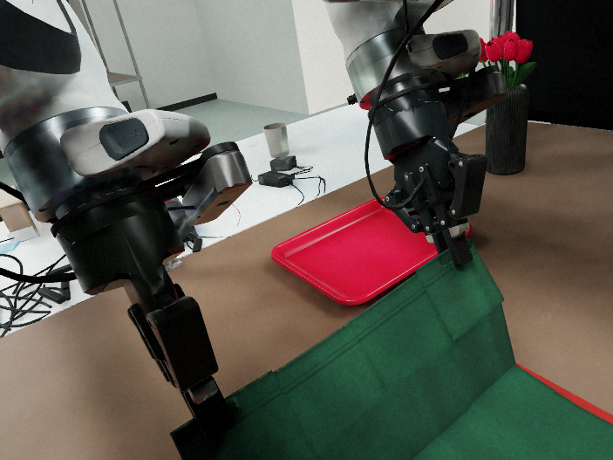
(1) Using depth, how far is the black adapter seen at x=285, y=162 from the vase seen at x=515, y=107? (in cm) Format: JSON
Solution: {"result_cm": 66.1}
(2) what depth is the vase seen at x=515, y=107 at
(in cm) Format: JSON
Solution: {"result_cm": 103.0}
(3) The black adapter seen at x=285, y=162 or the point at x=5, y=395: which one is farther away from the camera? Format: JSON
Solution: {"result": "black adapter seen at x=285, y=162"}
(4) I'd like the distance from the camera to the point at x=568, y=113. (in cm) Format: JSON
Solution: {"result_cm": 134.0}
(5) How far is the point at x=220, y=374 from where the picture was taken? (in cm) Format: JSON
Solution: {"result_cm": 66.3}
